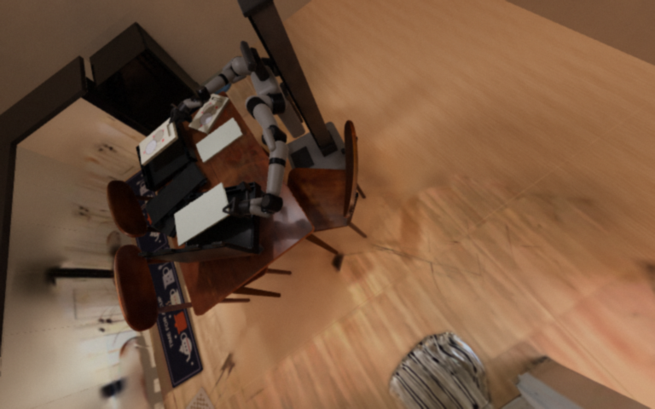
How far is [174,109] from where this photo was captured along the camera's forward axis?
1.241m

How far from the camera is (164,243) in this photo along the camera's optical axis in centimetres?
216.0

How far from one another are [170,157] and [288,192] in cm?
85.3

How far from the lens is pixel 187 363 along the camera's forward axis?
171.9cm

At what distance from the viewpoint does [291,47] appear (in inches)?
39.47

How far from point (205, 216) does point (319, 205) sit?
0.623 metres

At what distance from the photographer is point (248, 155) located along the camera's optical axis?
1.252m

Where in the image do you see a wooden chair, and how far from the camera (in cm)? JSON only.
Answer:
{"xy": [320, 187], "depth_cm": 140.1}

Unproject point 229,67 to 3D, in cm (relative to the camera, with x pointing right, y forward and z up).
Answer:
(-60.1, 137.8, 84.3)

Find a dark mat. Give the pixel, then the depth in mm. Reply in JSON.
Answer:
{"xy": [186, 355], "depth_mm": 1741}

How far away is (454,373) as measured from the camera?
1282 mm

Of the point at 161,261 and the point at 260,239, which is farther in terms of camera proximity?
the point at 161,261

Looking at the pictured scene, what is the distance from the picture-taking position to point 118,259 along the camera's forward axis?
1.115 meters

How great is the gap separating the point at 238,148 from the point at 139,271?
31.96 inches

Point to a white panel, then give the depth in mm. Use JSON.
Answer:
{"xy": [197, 212], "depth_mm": 980}

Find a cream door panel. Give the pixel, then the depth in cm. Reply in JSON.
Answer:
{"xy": [200, 124], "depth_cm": 141.9}

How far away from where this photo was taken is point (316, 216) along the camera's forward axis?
1.344 m

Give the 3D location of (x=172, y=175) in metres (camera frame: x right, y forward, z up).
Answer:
(-0.919, 1.328, 0.175)

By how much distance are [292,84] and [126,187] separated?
119.8cm

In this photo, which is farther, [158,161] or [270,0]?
[158,161]

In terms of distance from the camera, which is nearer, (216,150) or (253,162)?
(253,162)
